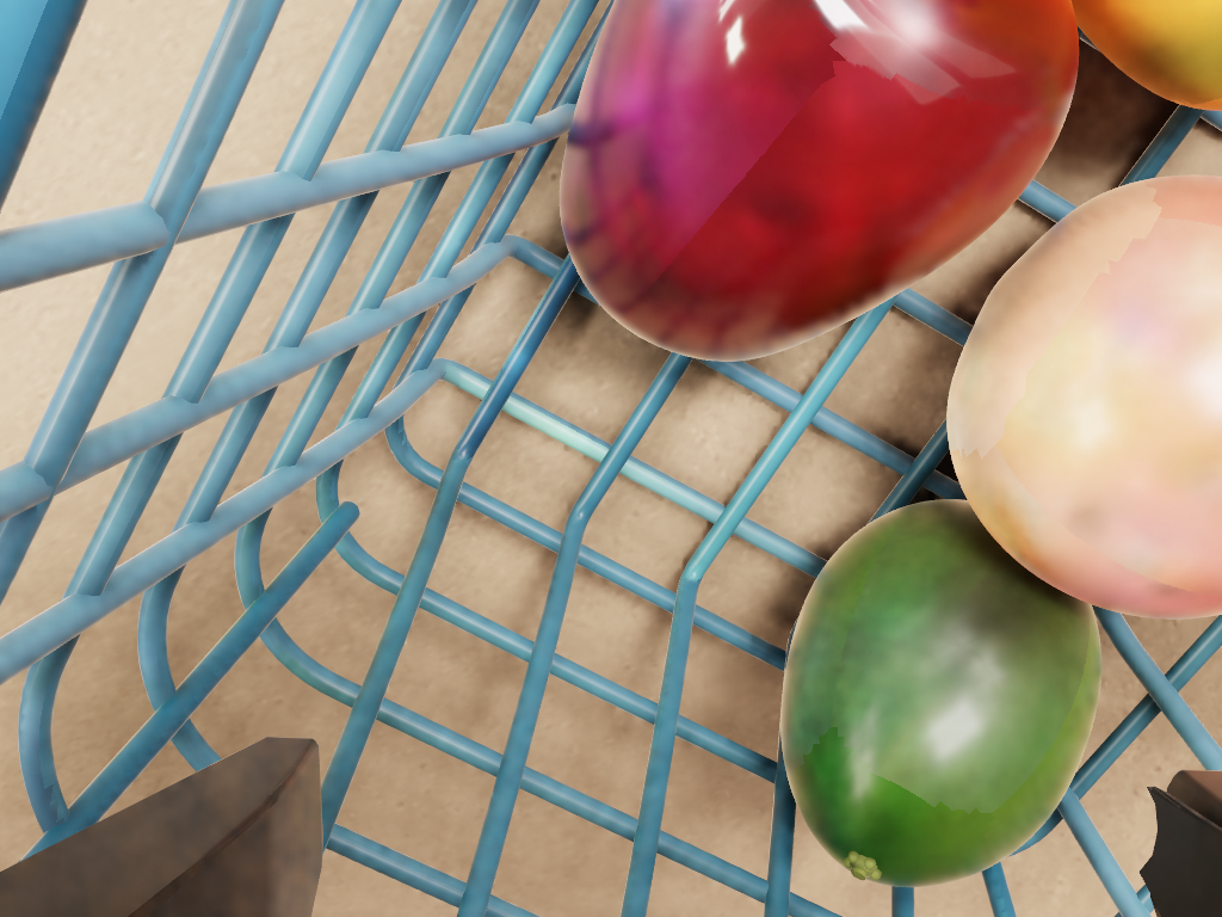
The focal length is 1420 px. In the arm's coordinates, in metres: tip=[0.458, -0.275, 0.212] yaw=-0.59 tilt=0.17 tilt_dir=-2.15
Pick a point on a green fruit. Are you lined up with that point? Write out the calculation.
Green fruit: pixel (918, 676)
Going straight down, the gripper lands at: (685, 302)
Error right in the image ≈ 0.044 m
Error up in the image ≈ -0.064 m
Image right, in the arm's axes = (cos(yaw), sin(yaw)) = (cos(-0.59), sin(-0.59)) = (0.831, -0.556)
Image up, in the arm's axes = (-sin(yaw), cos(yaw)) = (0.556, 0.831)
Move = error right * image right + error up * image up = 0.044 * (0.831, -0.556) + (-0.064) * (0.556, 0.831) = (0.001, -0.078) m
Target = tip + move = (0.458, -0.275) + (0.001, -0.078) = (0.459, -0.353) m
Length of the move = sqrt(0.001^2 + (-0.078)^2) = 0.078 m
Lined up (within 0.02 m)? 0.078 >= 0.02, so no
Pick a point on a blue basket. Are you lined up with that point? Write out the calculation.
Blue basket: pixel (59, 628)
Going straight down, the gripper lands at: (685, 302)
Error right in the image ≈ -0.076 m
Error up in the image ≈ -0.020 m
Image right, in the arm's axes = (cos(yaw), sin(yaw)) = (cos(-0.59), sin(-0.59)) = (0.831, -0.556)
Image up, in the arm's axes = (-sin(yaw), cos(yaw)) = (0.556, 0.831)
Move = error right * image right + error up * image up = -0.076 * (0.831, -0.556) + (-0.020) * (0.556, 0.831) = (-0.074, 0.026) m
Target = tip + move = (0.458, -0.275) + (-0.074, 0.026) = (0.384, -0.249) m
Length of the move = sqrt((-0.074)^2 + 0.026^2) = 0.078 m
Lined up (within 0.02 m)? 0.078 >= 0.02, so no
